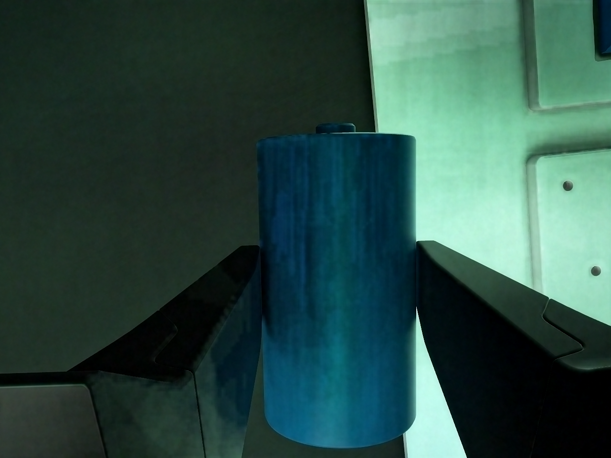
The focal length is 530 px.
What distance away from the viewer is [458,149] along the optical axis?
0.18 m

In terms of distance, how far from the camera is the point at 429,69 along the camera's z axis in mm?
176

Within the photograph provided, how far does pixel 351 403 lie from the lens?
98 millimetres

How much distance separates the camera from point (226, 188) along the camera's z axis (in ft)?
0.61

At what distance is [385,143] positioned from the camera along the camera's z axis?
0.10 metres

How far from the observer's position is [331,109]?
0.18 meters

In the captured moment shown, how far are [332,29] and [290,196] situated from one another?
10.4 centimetres

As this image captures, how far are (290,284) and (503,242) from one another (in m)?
0.11

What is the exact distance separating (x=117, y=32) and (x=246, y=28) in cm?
4.3

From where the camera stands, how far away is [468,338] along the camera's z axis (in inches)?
3.31

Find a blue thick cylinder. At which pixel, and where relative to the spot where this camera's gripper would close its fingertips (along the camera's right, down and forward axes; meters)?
(319, 294), offset (-0.003, 0.004, -0.017)

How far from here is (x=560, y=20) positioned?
0.549ft

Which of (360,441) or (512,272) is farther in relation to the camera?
(512,272)

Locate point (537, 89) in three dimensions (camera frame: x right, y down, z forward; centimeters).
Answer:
(7.4, -4.5, 17.0)

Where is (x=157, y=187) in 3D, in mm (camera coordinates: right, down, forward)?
(-51, -14, 184)

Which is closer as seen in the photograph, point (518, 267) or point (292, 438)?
point (292, 438)

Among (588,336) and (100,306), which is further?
(100,306)
